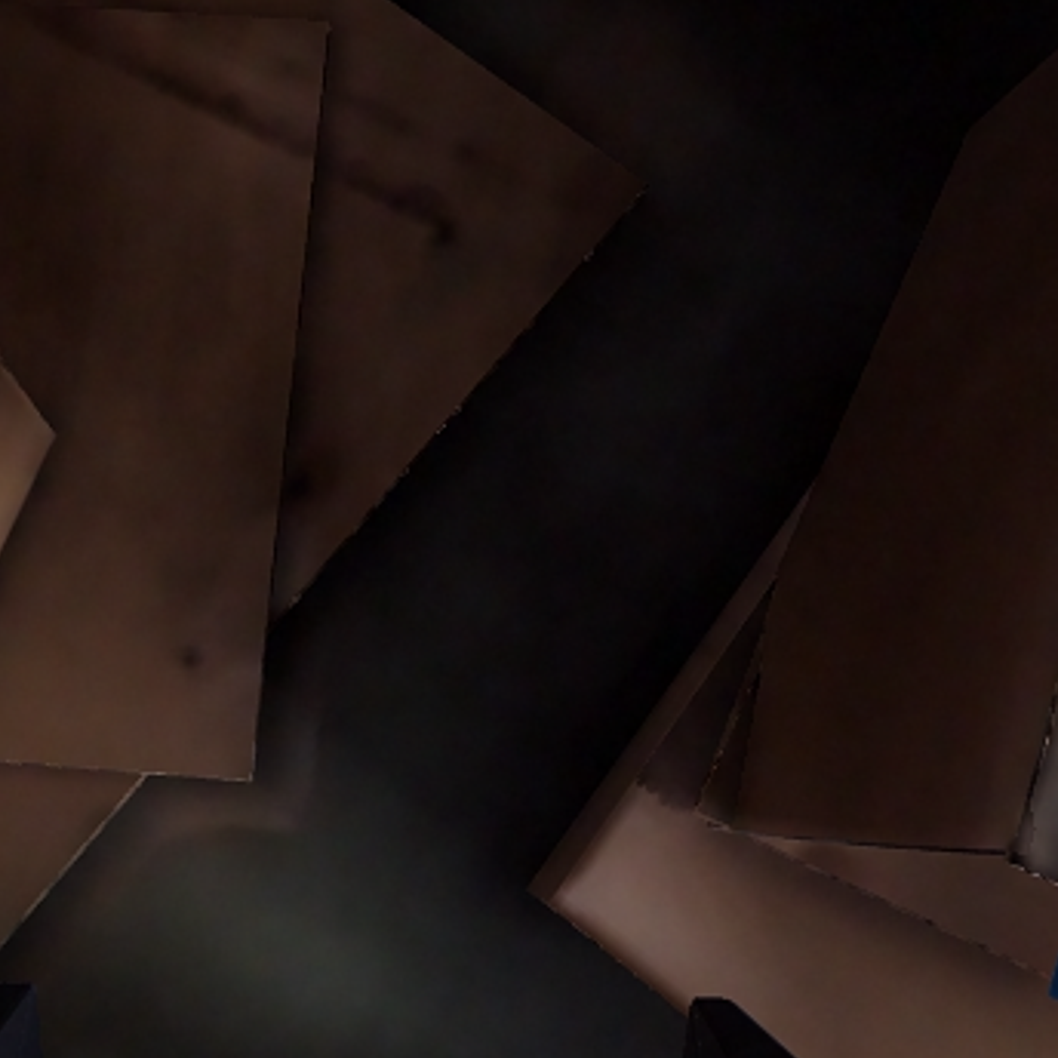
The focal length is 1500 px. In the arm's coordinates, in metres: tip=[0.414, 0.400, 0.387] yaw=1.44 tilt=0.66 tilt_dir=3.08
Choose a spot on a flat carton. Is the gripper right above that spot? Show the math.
Flat carton: at (453, 152)
Going straight down, the gripper lands at: (430, 954)
Error right in the image ≈ 0.002 m
Error up in the image ≈ 0.255 m
Image right, in the arm's axes = (cos(yaw), sin(yaw)) = (cos(1.44), sin(1.44)) = (0.130, 0.991)
Image up, in the arm's axes = (-sin(yaw), cos(yaw)) = (-0.991, 0.130)
Move = error right × image right + error up × image up = 0.002 × (0.130, 0.991) + 0.255 × (-0.991, 0.130) = (-0.252, 0.035) m
New position = tip + move = (0.414, 0.400) + (-0.252, 0.035) = (0.162, 0.435) m
Length of the move = √((-0.252)² + 0.035²) = 0.254 m
Lined up (within 0.02 m)? 0.254 ≥ 0.02, so no
